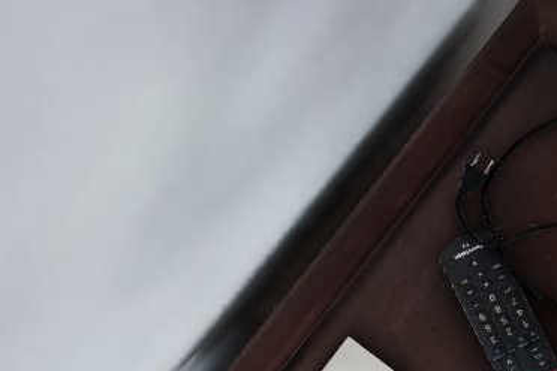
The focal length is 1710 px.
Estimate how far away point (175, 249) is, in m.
1.232
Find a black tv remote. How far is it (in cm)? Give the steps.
Location: (490, 281)
Edge pixels: (491, 364), (546, 337)
Size in the image = sqrt((546 - 491)^2 + (364 - 337)^2) = 61 px
Physical size ≈ 5.1 cm
Distance from the camera = focal length * physical size / size in the image = 1710 * 5.1 / 61 = 143.0 cm
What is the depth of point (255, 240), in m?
1.391
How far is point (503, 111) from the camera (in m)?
1.465
